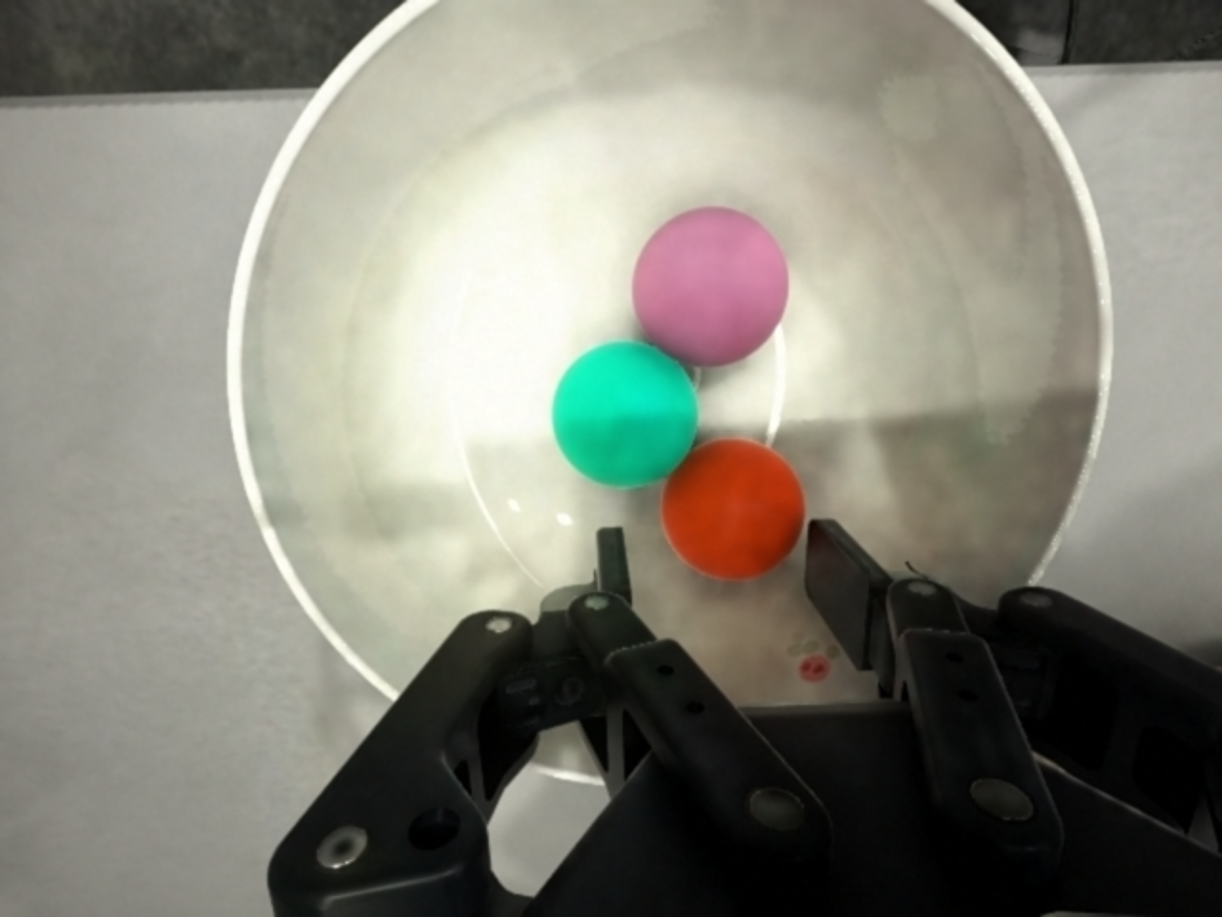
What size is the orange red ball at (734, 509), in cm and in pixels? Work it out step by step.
Physical span ≈ 3.8 cm
Edges: (660, 509), (805, 509)
Span in the image = 805 - 660 = 145 px
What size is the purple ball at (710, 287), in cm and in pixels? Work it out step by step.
Physical span ≈ 3.8 cm
Edges: (710, 206), (710, 366)
Span in the image = 366 - 206 = 160 px
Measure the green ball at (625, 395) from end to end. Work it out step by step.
Physical span ≈ 3.9 cm
Edges: (625, 340), (625, 488)
Span in the image = 488 - 340 = 148 px
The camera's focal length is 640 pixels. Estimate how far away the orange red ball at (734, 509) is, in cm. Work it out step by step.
Distance = focal length · physical span / span in the image = 640 · 3.8 / 145 = 16.8 cm
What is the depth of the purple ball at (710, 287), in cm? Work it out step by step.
Distance = focal length · physical span / span in the image = 640 · 3.8 / 160 = 15.2 cm
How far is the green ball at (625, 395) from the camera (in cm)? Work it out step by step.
Distance = focal length · physical span / span in the image = 640 · 3.9 / 148 = 16.9 cm
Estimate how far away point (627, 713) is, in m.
0.098
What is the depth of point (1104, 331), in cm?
12.7
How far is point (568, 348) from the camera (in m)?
0.190
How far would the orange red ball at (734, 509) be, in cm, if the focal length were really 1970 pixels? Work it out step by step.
Distance = focal length · physical span / span in the image = 1970 · 3.8 / 145 = 51.6 cm
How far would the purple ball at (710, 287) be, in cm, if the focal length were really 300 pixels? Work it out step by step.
Distance = focal length · physical span / span in the image = 300 · 3.8 / 160 = 7.1 cm
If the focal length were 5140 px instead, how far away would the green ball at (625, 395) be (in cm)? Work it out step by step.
Distance = focal length · physical span / span in the image = 5140 · 3.9 / 148 = 135.4 cm
